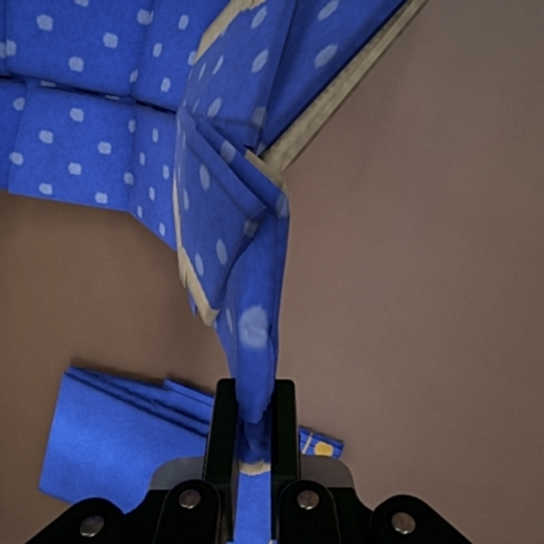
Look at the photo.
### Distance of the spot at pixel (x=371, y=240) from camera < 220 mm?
No

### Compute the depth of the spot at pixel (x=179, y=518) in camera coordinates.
89 mm

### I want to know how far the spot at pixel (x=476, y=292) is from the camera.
335 mm

